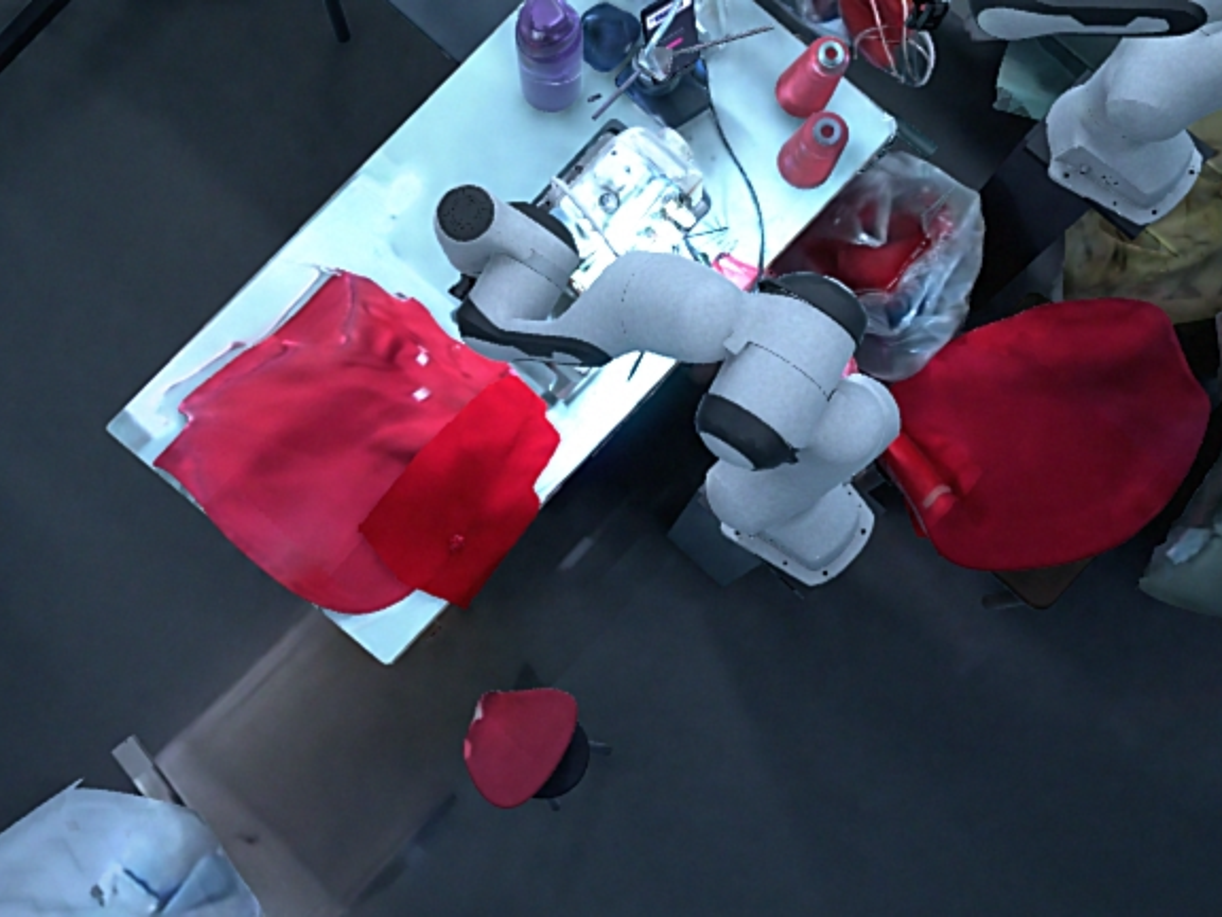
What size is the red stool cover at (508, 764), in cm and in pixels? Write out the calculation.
Actual size: about 19.1 cm
Endpoints: (494, 805), (535, 690)
Size in the image = sqrt((535 - 494)^2 + (805 - 690)^2) = 122 px
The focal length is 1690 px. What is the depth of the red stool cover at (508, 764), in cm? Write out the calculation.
Distance from the camera = focal length * actual size / size in the image = 1690 * 19.1 / 122 = 264.6 cm
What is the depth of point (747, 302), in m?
1.749
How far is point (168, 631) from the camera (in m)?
3.183
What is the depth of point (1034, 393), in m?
2.640
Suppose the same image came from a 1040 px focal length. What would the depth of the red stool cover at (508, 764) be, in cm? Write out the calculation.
Distance from the camera = focal length * actual size / size in the image = 1040 * 19.1 / 122 = 162.8 cm
